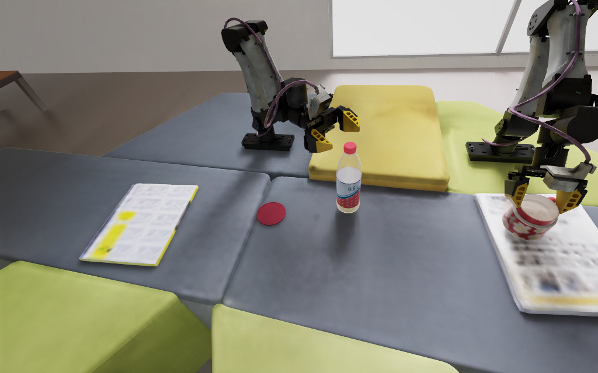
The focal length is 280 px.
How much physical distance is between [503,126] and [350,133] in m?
0.459

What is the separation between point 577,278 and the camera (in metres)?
0.617

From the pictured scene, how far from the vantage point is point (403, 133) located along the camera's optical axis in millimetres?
996

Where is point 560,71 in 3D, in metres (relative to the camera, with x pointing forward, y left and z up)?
(0.606, -0.564, 0.249)

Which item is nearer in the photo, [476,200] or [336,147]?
[476,200]

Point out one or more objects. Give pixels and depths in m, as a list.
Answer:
- clear water bottle [349, 169]: 0.706 m
- red round coaster [273, 214]: 0.849 m

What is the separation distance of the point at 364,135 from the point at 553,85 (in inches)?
20.32

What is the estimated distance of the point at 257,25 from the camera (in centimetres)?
77.0

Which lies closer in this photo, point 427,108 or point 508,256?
point 508,256

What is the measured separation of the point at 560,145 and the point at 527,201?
16.4 centimetres

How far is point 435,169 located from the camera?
85.7 centimetres

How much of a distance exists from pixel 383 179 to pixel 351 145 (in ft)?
0.802

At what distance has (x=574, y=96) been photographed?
23.20 inches

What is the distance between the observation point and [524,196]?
0.638 m

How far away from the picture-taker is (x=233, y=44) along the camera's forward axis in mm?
802

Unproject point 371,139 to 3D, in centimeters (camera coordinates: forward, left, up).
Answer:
(99.1, -25.5, 16.6)

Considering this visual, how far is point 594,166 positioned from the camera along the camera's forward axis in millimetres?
534

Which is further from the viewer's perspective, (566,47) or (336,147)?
(336,147)
